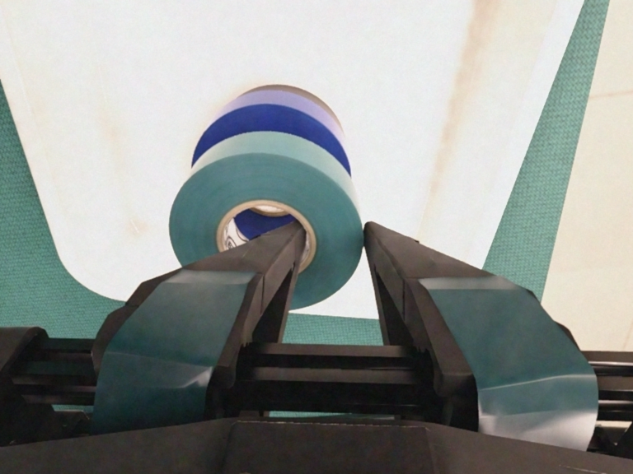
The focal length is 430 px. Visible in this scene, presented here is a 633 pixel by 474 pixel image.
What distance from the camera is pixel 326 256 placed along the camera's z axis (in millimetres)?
163

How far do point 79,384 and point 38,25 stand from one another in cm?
16.2

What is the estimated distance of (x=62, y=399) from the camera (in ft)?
0.297

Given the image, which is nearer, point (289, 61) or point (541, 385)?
point (541, 385)

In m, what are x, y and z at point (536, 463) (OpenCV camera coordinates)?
(0.030, 0.031, 0.059)

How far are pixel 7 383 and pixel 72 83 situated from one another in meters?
0.162

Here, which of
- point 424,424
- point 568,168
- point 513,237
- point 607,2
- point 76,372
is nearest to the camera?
point 424,424

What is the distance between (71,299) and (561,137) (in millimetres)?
329

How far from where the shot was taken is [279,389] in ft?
0.282

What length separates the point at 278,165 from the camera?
0.142 metres

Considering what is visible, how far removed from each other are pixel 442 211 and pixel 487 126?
5.8cm

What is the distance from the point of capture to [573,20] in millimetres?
160

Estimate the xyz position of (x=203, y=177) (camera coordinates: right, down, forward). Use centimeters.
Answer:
(-3.8, -2.0, 14.5)

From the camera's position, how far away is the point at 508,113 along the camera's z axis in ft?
0.613

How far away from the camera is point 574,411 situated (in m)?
0.072

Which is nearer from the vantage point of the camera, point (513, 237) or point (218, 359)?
point (218, 359)

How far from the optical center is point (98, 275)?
0.241m

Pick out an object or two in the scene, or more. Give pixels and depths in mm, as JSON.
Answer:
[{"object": "teal tape", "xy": [211, 194], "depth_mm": 149}]
